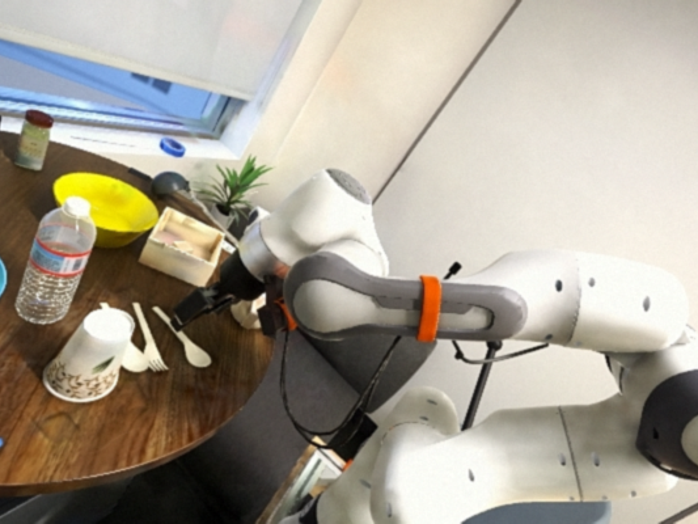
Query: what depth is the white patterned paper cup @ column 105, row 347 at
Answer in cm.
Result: 48 cm
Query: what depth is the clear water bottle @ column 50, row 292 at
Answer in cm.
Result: 53 cm
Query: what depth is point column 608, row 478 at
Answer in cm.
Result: 47 cm
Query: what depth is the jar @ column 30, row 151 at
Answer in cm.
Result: 77 cm
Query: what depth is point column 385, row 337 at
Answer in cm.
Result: 181 cm
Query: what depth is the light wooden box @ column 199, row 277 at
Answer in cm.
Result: 80 cm
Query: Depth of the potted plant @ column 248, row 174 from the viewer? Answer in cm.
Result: 177 cm
